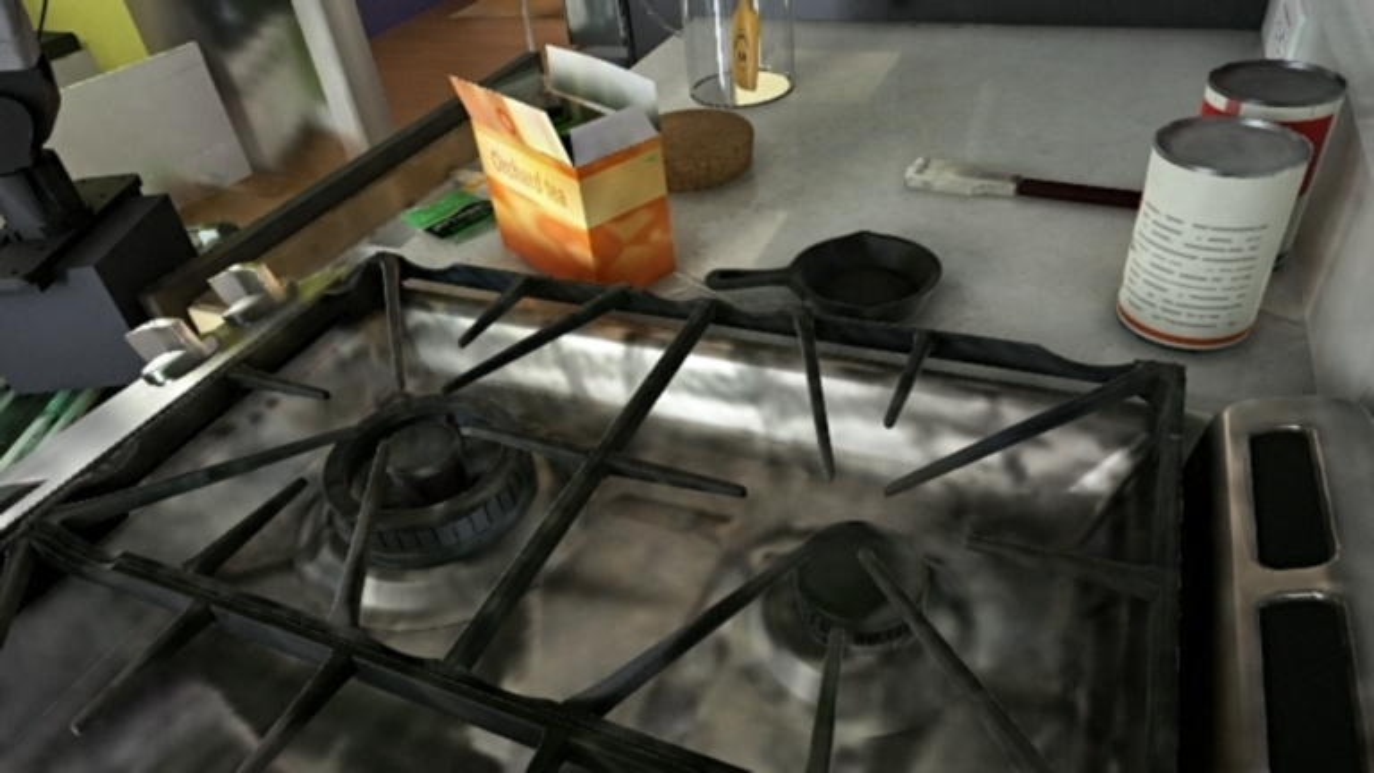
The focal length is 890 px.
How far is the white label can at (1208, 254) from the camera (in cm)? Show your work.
Actual span ≈ 13.3 cm
Opposite edges: (1186, 352), (1240, 116)
Span in pixels = √((1240 − 1186)² + (352 − 116)²) = 242 px
Depth = focal length × actual span / span in pixels = 890 × 13.3 / 242 = 48.9 cm
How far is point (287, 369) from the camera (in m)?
0.574
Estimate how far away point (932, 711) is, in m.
0.387
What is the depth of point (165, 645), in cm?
36.4
